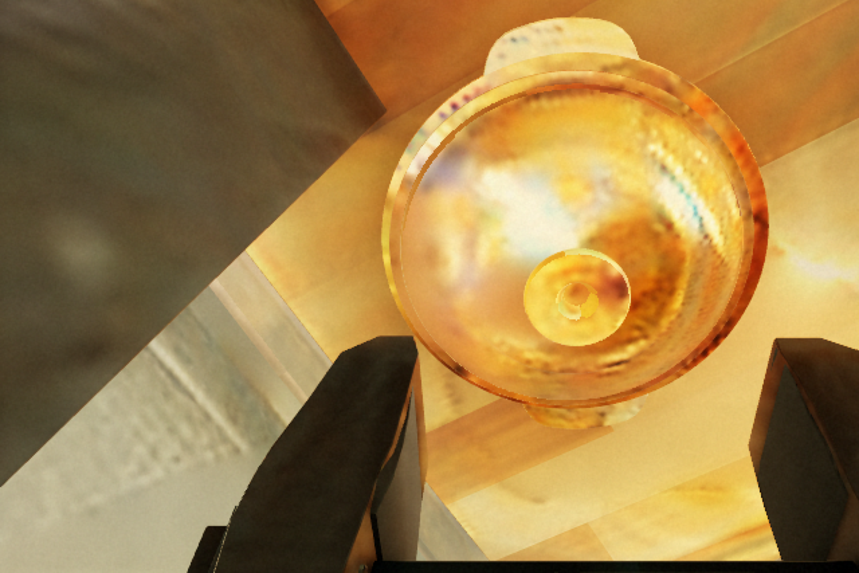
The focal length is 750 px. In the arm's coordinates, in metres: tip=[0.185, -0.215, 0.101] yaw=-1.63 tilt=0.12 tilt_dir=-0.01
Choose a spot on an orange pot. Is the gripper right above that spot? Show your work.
Orange pot: at (509, 50)
Spot straight below the gripper: (572, 283)
Offset right in the picture ≈ -0.014 m
Offset up in the picture ≈ 0.043 m
Picture right, in the arm's axes = (cos(yaw), sin(yaw)) = (cos(-1.63), sin(-1.63)) = (-0.059, -0.998)
Picture up, in the arm's axes = (-sin(yaw), cos(yaw)) = (0.998, -0.059)
Move = offset right × picture right + offset up × picture up = -0.014 × (-0.059, -0.998) + 0.043 × (0.998, -0.059) = (0.044, 0.011) m
Goal = tip + move = (0.185, -0.215) + (0.044, 0.011) = (0.229, -0.204) m
Length of the move = √(0.044² + 0.011²) = 0.045 m
Lined up (within 0.02 m)? 0.045 ≥ 0.02, so no
